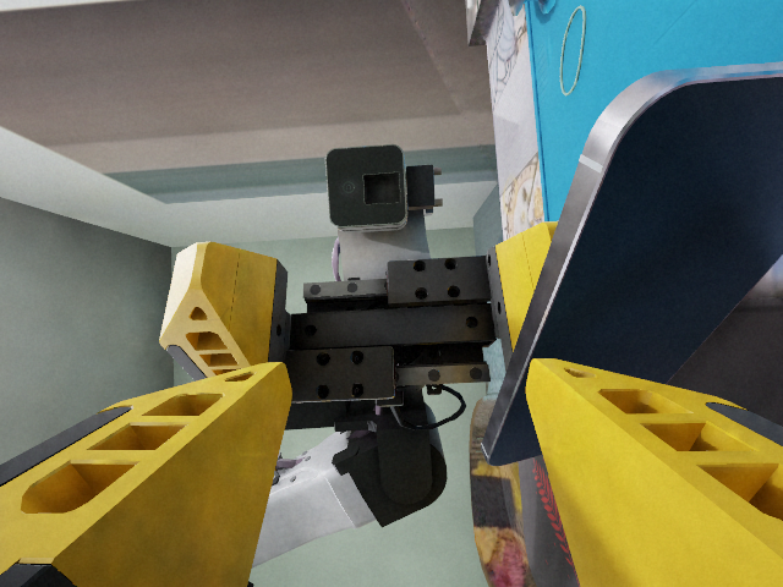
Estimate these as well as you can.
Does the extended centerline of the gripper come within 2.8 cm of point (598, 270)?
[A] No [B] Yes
A
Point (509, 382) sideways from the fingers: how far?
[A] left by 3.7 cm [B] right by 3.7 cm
B
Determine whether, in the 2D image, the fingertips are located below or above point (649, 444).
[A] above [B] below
A
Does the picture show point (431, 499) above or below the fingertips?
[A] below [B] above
A
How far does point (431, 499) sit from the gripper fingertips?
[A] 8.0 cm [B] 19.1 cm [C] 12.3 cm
B
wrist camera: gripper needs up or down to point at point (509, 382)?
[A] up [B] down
B
